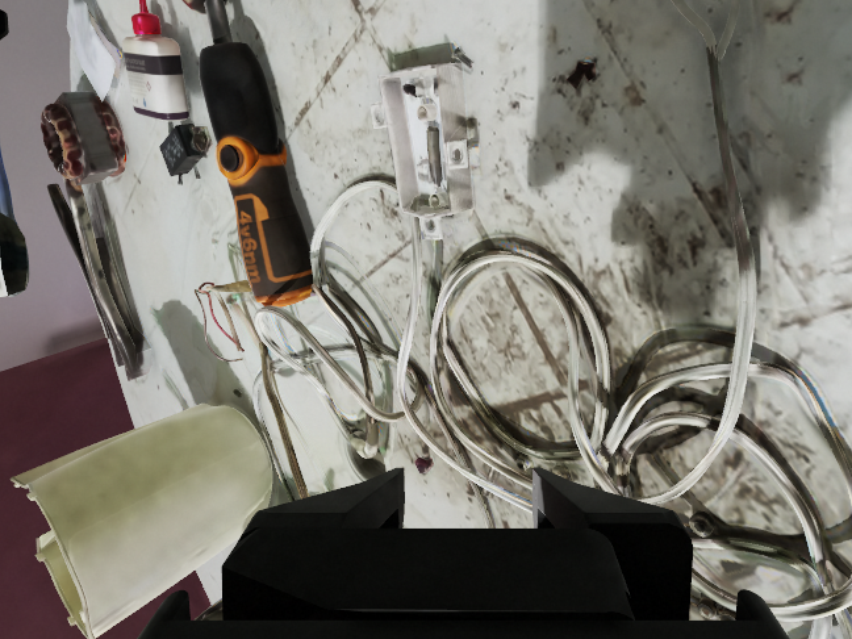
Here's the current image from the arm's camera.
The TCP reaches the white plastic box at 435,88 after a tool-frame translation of 1.7 centimetres left, 13.7 centimetres up and 13.4 centimetres forward.
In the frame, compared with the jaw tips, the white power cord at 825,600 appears lower.
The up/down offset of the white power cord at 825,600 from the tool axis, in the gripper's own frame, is 5.4 centimetres down.
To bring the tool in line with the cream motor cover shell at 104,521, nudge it left.
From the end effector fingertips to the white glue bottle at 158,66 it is 42.4 centimetres.
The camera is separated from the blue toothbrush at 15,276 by 33.7 centimetres.
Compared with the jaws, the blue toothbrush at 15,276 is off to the left.
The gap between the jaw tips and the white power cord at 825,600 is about 14.0 centimetres.
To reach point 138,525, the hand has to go left.
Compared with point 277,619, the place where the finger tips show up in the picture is higher.
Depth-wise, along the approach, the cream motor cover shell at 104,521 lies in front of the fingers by 24.8 centimetres.
